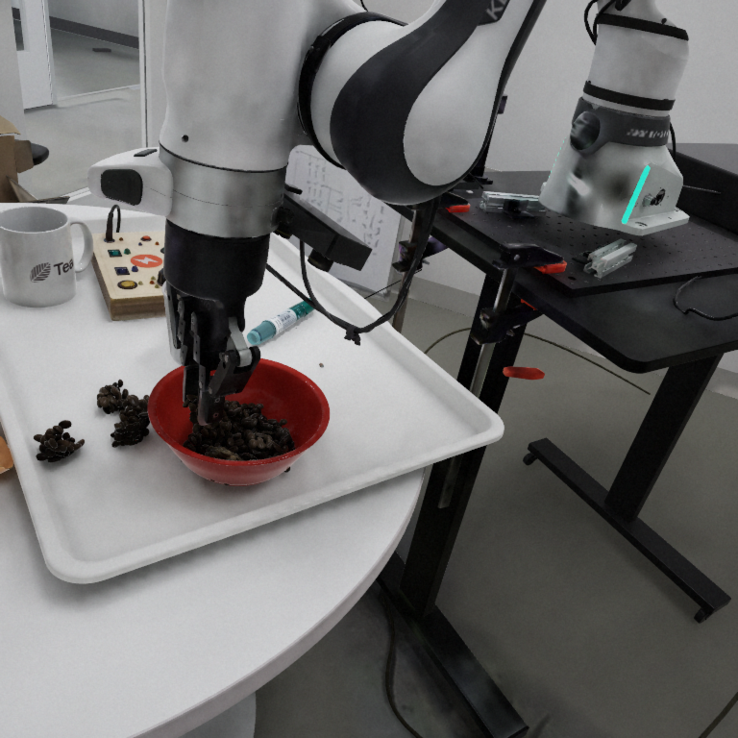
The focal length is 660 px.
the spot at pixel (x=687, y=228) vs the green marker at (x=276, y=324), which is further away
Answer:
the spot at pixel (x=687, y=228)
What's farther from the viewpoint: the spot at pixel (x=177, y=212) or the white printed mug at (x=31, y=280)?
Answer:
the white printed mug at (x=31, y=280)
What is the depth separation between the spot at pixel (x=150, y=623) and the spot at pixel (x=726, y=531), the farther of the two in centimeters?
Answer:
129.2 cm
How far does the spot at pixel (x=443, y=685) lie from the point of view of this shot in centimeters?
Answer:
126.2 cm
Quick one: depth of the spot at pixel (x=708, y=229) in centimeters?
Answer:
113.5 cm
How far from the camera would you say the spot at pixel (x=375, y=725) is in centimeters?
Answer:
117.8 cm
